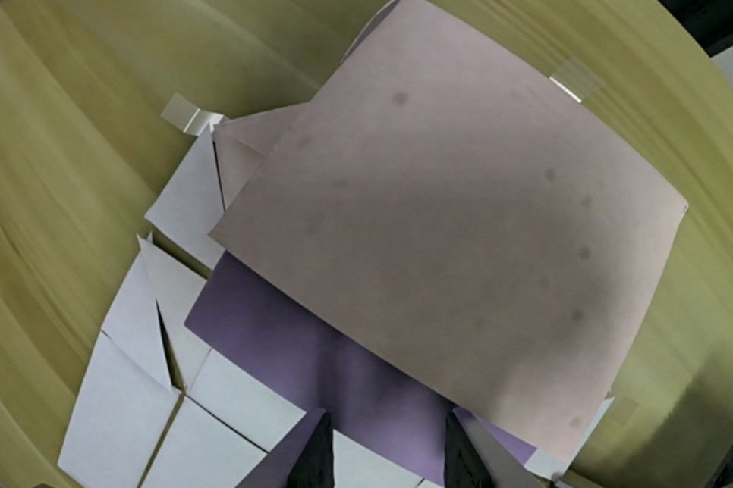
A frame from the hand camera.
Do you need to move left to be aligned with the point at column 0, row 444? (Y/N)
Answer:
Y
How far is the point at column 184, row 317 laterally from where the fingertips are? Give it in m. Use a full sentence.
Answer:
In the left-right direction, the point at column 184, row 317 is displaced from the claw by 0.099 meters left.
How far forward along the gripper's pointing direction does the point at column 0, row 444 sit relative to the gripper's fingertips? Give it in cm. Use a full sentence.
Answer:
Measured along the approach axis, the fingertips are short of the point at column 0, row 444 by 9.1 centimeters.
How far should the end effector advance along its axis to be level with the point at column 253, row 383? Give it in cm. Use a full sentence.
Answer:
Along the gripper's pointing direction, the point at column 253, row 383 lies ahead of the fingertips by 7.6 centimeters.
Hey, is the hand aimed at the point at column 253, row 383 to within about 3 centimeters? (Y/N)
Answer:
N
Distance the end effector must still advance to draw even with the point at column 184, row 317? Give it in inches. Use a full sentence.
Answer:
Looking down the gripper's axis, the fingertips are behind the point at column 184, row 317 by 2.7 inches.
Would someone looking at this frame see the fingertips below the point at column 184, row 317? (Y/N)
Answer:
Y.
